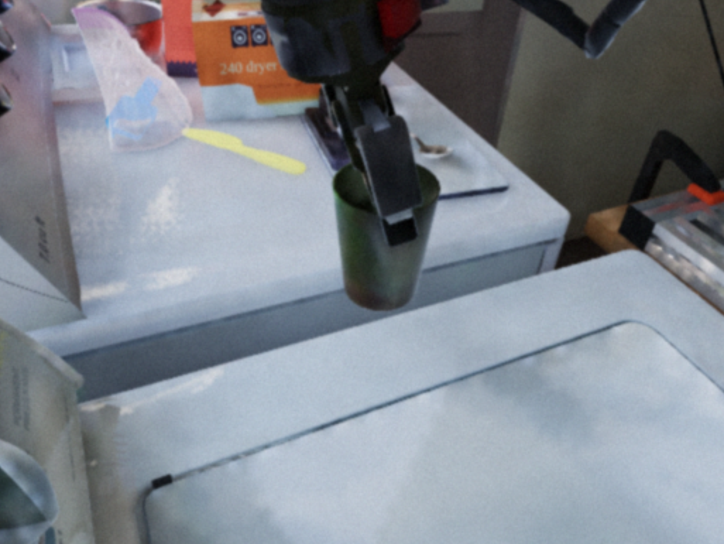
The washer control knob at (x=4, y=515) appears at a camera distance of 26 cm.
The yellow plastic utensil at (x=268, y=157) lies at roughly 71 cm from the camera.
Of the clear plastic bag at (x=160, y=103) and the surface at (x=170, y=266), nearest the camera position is the surface at (x=170, y=266).
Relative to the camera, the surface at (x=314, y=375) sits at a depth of 47 cm.
